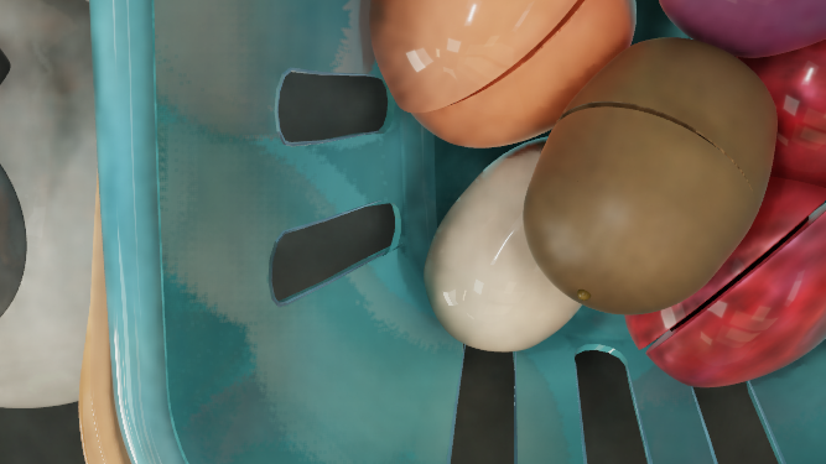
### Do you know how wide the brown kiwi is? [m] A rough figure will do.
0.04 m.

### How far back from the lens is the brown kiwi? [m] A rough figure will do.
0.17 m.

